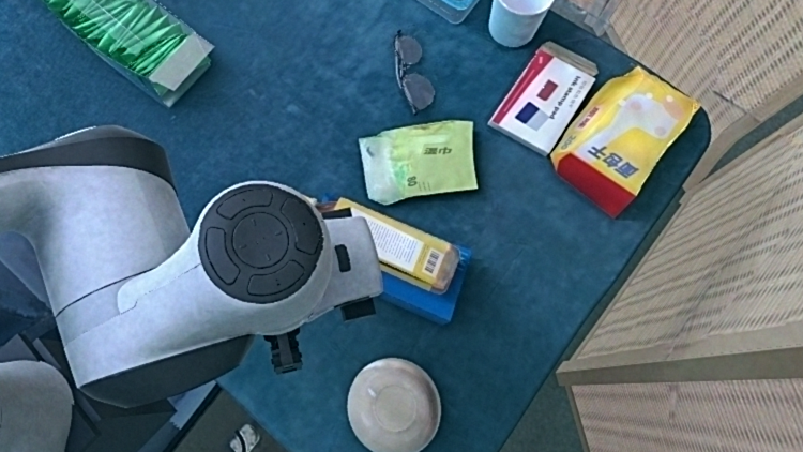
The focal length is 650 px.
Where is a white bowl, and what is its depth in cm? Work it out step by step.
Pixel: (384, 394)
Edge pixels: (348, 408), (440, 408)
Span in the image = 440 - 348 = 92 px
True span: about 10.9 cm
Depth = focal length * true span / span in the image = 650 * 10.9 / 92 = 77.0 cm
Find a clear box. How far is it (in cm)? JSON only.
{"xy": [120, 21], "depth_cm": 84.0}
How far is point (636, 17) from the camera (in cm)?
157.3
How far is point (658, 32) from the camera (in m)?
1.483
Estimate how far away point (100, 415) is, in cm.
83.1
